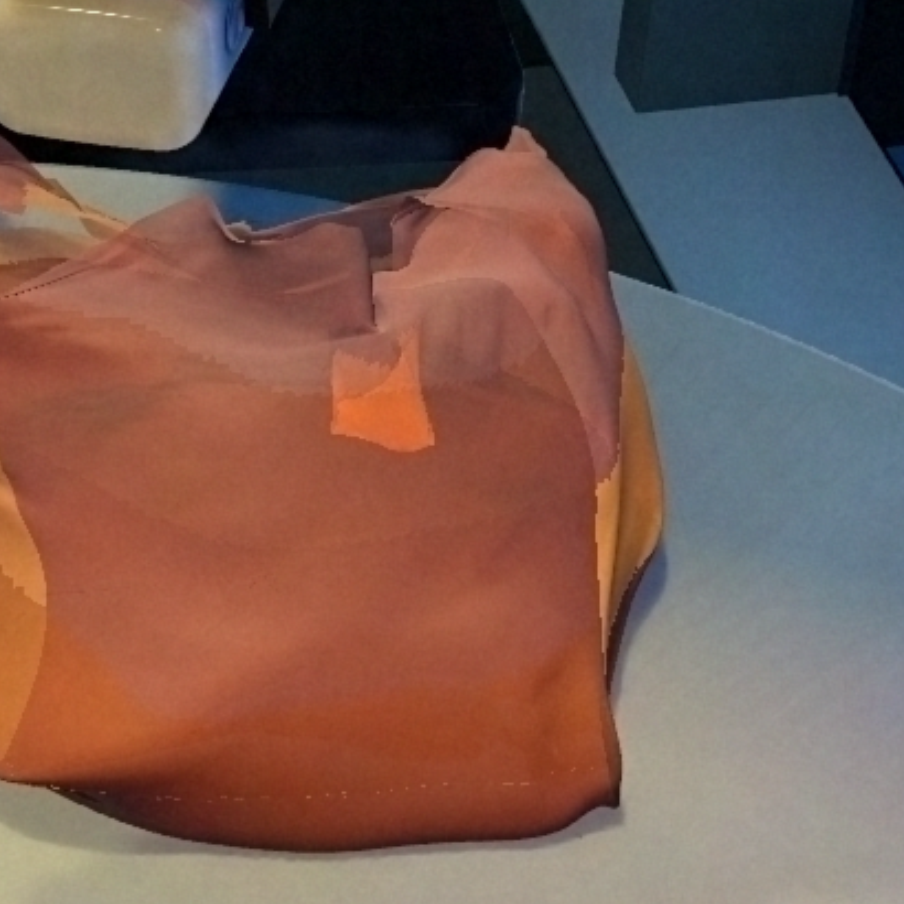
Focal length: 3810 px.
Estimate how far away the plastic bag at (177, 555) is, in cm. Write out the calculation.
Real size ~ 15.3 cm
Opposite edges: (138, 826), (226, 225)
Size in pixels = sqrt((226 - 138)**2 + (826 - 225)**2) = 607 px
Distance = focal length * real size / size in pixels = 3810 * 15.3 / 607 = 96.0 cm
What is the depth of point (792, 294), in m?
2.887
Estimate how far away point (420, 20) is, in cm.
141.1
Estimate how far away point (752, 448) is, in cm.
111.1
